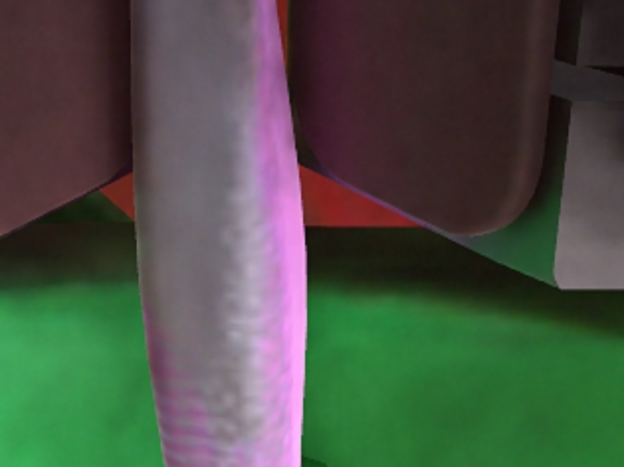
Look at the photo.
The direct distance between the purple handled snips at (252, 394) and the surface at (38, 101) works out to 3.6 cm.
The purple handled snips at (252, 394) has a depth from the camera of 13.2 cm.
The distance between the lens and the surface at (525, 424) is 16.9 cm.
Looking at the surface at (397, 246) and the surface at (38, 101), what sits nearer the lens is the surface at (38, 101).
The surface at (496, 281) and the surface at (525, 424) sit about 1.9 cm from each other.
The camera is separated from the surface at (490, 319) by 16.2 cm.
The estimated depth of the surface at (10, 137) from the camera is 11.1 cm.
